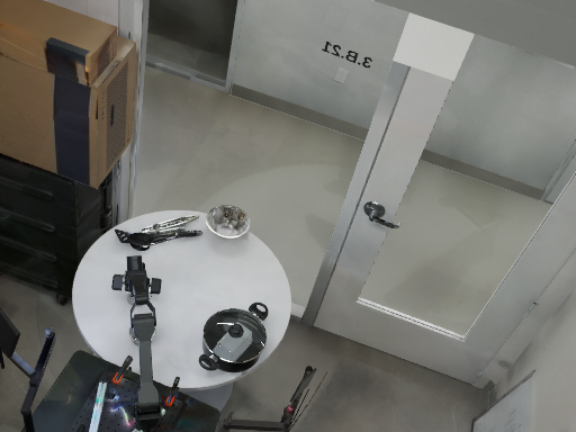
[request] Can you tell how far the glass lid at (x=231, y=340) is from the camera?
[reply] 2.65 metres.
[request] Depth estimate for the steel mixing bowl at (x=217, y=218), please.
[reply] 3.20 metres.
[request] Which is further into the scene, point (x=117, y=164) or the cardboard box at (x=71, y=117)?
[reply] Point (x=117, y=164).
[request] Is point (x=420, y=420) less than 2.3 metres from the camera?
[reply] No.
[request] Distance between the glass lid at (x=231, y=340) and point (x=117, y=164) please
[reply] 1.16 metres.
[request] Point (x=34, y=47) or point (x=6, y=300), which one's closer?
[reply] Point (x=34, y=47).
